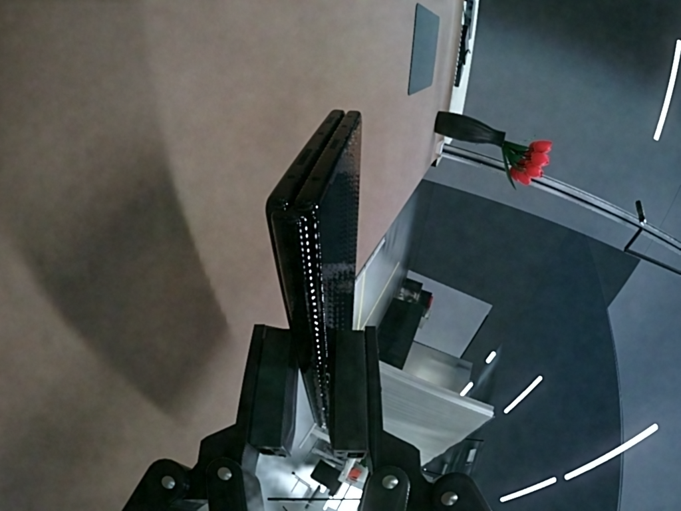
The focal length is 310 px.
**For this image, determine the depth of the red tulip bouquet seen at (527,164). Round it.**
71 centimeters or so.

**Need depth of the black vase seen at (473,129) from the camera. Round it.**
Close to 73 centimeters.

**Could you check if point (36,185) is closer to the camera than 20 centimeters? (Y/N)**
Y

